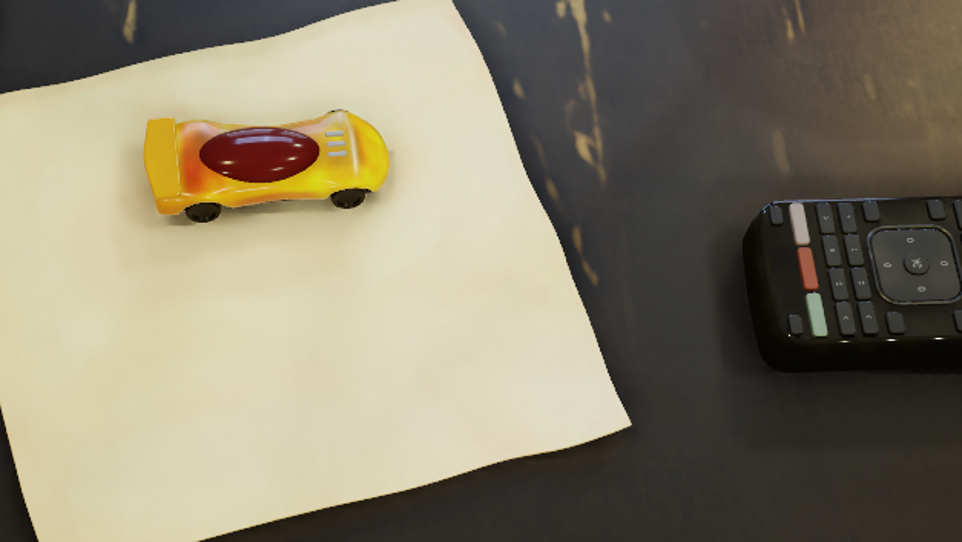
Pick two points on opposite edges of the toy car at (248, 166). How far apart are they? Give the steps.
Actual span: about 7.2 cm
Edge pixels: (145, 171), (389, 160)
Apparent span = sqrt((389 - 145)^2 + (171 - 160)^2) = 244 px
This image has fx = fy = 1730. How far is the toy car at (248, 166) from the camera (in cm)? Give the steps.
Distance from the camera = focal length * actual span / apparent span = 1730 * 7.2 / 244 = 51.0 cm
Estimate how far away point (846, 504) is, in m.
0.482
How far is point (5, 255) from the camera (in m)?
0.506
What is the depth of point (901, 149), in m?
0.547
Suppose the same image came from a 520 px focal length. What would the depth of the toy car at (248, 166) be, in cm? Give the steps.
Distance from the camera = focal length * actual span / apparent span = 520 * 7.2 / 244 = 15.3 cm
